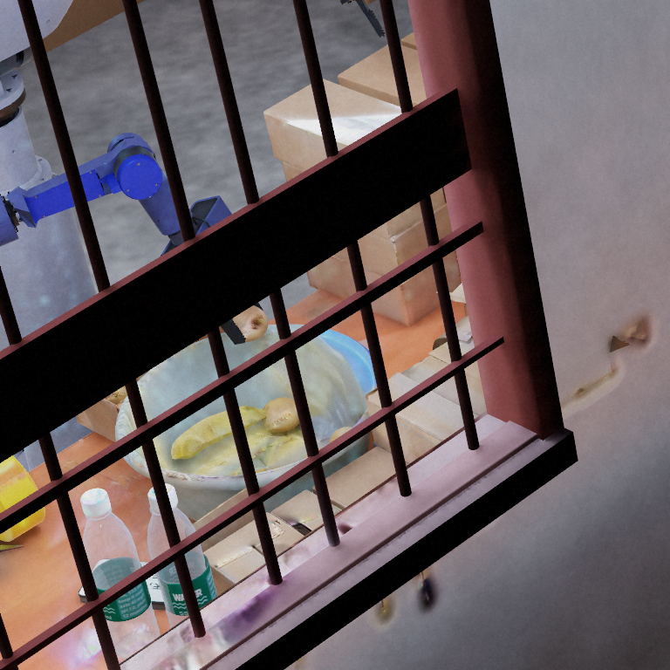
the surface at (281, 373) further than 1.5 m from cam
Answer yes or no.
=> Yes
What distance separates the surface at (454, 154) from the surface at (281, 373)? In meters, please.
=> 0.73
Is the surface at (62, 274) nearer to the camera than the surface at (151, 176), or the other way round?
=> surface at (151, 176)
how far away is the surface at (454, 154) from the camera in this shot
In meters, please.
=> 2.92
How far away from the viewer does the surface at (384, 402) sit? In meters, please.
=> 2.99
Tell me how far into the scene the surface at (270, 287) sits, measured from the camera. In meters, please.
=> 2.81
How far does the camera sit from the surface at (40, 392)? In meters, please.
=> 2.65
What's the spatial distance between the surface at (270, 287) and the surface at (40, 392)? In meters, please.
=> 0.29
